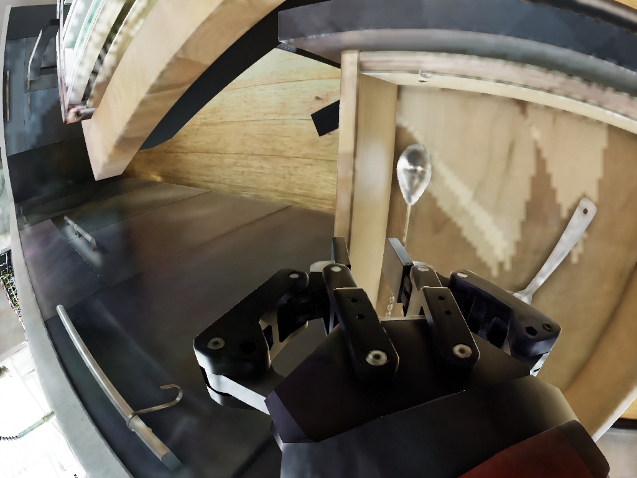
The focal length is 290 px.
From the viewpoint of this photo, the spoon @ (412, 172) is 22 cm away.
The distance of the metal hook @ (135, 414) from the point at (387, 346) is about 26 cm.
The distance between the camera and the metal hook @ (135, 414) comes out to 19 cm.
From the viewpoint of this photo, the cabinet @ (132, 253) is 58 cm away.
